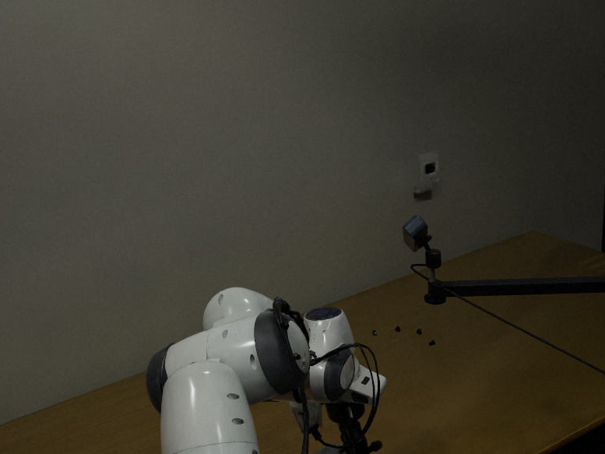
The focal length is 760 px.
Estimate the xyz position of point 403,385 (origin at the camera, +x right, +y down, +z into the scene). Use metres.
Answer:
(0.260, 0.410, 1.976)

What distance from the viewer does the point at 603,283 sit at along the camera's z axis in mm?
1295

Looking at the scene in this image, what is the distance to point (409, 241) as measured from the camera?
132.0cm

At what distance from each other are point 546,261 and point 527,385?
774 millimetres

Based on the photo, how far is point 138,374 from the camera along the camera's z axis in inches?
84.03

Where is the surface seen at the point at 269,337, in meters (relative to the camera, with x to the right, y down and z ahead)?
(-0.040, 0.135, 0.926)

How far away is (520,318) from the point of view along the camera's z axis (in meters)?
2.26

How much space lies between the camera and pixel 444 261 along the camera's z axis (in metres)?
2.68

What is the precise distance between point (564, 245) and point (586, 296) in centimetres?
39.7

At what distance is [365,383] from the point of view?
141.3 centimetres

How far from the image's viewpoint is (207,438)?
0.82 m

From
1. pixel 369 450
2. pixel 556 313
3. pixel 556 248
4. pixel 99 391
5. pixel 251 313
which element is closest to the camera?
pixel 251 313

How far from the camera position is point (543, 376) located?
196.5 cm

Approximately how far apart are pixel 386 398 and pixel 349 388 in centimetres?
55.7

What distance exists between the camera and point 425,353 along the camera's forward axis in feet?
6.95

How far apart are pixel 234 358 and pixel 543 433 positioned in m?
1.08

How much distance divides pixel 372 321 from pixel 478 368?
0.40 meters

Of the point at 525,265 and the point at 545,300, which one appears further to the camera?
the point at 525,265

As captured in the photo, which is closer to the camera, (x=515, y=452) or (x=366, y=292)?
(x=515, y=452)

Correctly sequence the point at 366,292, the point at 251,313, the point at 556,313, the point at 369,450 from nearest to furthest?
the point at 251,313 < the point at 369,450 < the point at 556,313 < the point at 366,292

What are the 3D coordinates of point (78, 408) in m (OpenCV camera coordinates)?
(-0.595, 0.482, 1.999)

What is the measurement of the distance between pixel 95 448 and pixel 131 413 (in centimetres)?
15.4
